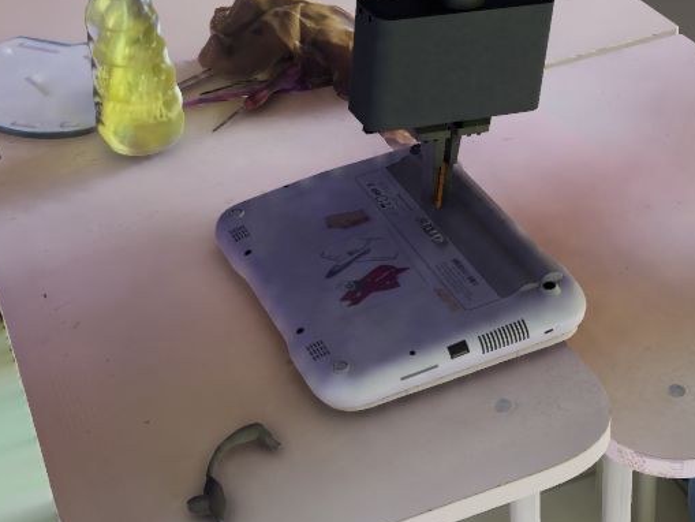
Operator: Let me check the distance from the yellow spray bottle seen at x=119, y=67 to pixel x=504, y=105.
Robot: 38.1 cm
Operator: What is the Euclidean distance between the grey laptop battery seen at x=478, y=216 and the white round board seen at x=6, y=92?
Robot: 55.1 cm
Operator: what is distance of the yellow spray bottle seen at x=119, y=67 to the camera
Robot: 124.3 cm
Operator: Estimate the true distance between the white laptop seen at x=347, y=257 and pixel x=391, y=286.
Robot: 5.2 cm
